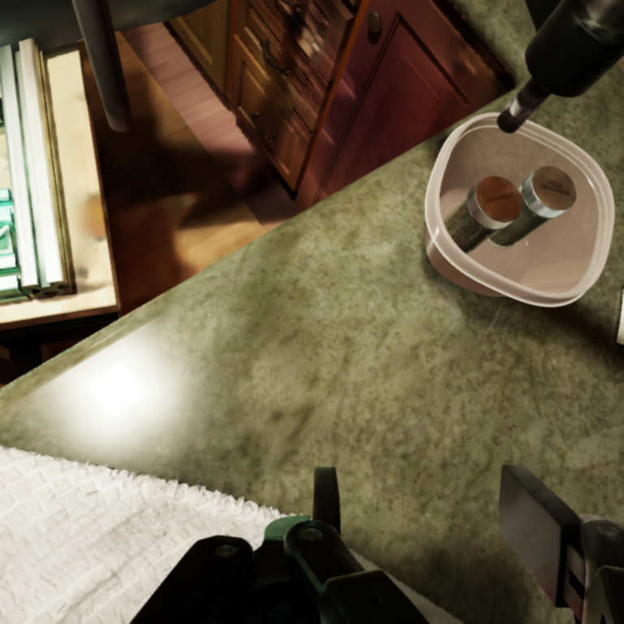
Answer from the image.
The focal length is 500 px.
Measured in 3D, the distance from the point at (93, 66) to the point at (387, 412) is 48.0 centimeters.
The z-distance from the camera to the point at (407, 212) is 50.7 centimeters.
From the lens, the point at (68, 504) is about 35.4 centimeters away.
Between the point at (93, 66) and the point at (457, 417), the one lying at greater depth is the point at (93, 66).
